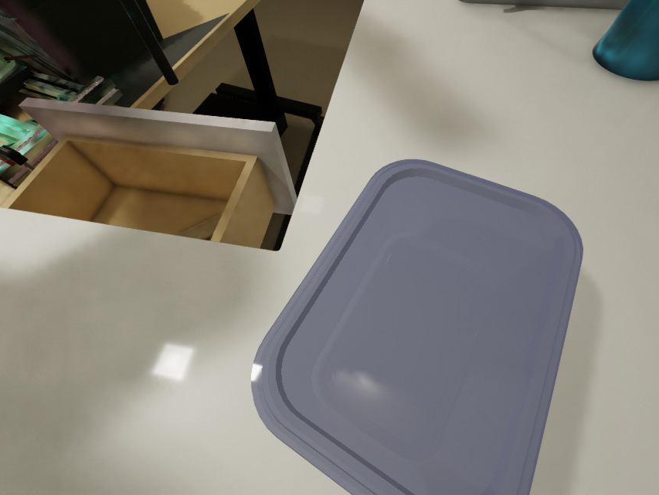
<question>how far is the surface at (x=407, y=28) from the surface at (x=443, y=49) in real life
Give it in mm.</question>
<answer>~62 mm</answer>
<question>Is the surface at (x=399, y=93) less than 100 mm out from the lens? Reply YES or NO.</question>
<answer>NO</answer>
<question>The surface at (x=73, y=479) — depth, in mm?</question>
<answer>~172 mm</answer>
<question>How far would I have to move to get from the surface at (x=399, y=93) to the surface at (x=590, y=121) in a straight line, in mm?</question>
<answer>~182 mm</answer>
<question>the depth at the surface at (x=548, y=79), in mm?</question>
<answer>~303 mm</answer>
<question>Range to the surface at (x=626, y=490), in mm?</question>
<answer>~146 mm</answer>
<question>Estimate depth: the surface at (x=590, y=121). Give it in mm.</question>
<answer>~270 mm</answer>
